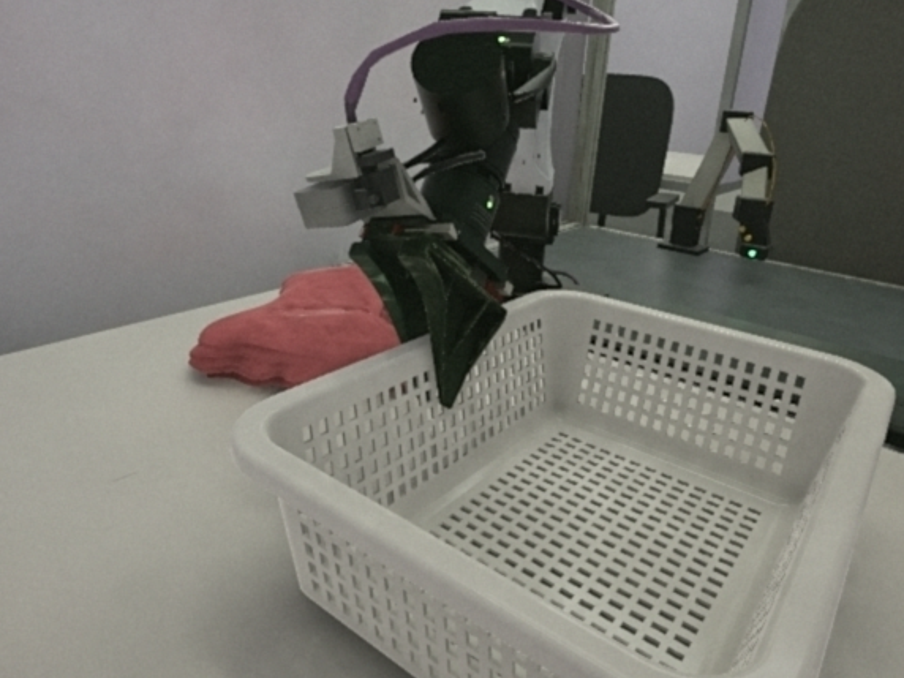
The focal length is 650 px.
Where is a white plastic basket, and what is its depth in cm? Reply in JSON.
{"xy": [767, 628], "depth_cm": 21.9}
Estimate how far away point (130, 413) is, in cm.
54.0
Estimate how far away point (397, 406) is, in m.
0.413
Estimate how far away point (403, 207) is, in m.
0.405
